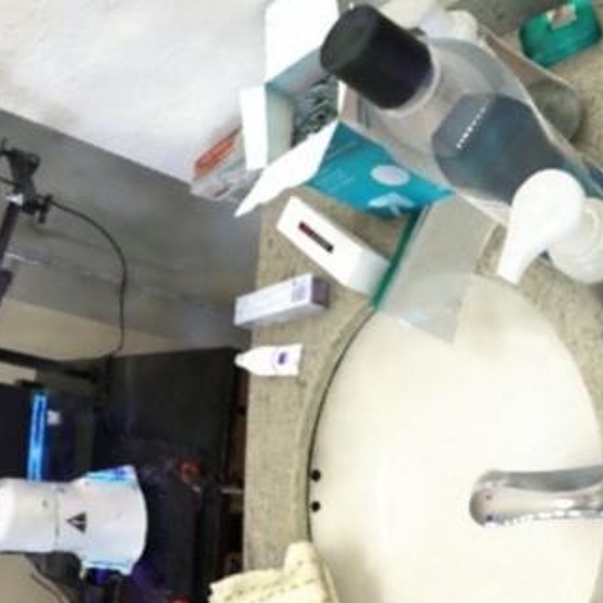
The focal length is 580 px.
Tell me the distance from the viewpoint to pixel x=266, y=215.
The z-distance from the camera to pixel x=266, y=215 is 781 mm.
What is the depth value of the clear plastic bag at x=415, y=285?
From the lens, the clear plastic bag at x=415, y=285 is about 535 mm away.
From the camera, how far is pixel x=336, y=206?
The depth of pixel x=336, y=206 is 668 mm.
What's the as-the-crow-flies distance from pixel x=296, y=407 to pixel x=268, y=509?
The straight-line distance between pixel x=296, y=407 and pixel x=268, y=509 is 125 mm.
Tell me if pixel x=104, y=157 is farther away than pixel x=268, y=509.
yes
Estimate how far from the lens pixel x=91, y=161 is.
Pixel x=91, y=161 sits 1147 mm from the camera.
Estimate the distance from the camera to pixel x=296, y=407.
The camera depth at pixel x=296, y=407 is 636 mm.
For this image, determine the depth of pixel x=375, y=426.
The camera is separated from pixel x=375, y=426 by 659 mm.
